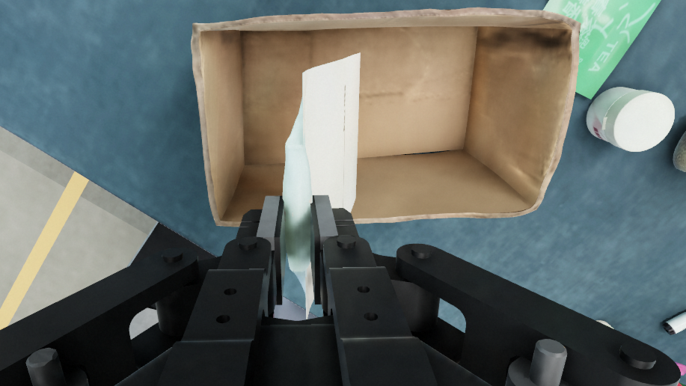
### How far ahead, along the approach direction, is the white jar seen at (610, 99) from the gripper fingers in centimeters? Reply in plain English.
To be level with the white jar seen at (610, 99), the gripper must still advance 29.0 centimetres.

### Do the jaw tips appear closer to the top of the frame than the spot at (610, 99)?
No.

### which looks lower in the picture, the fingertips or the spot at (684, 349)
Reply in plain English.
The spot at (684, 349) is lower in the picture.

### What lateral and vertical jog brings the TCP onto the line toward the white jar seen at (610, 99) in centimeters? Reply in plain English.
In the wrist camera view, aligning the jaws with the white jar seen at (610, 99) takes a move of 29.4 centimetres to the right and 0.1 centimetres up.

